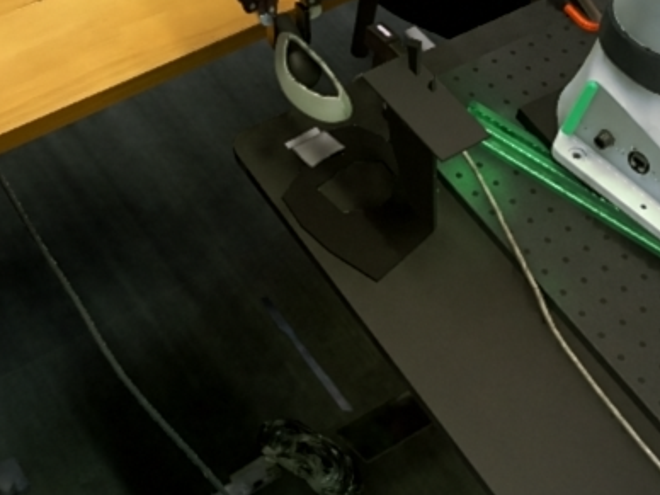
- Pixel (439, 449) is how far from the camera, in inches? A rough figure will do.
- Around 74 in
- distance from camera to pixel (296, 213), in inches? A rough figure will do.
- Around 42 in
- What's the spatial distance between pixel (56, 320) and pixel (439, 449), in inches? A rough figure will do.
- Around 26 in
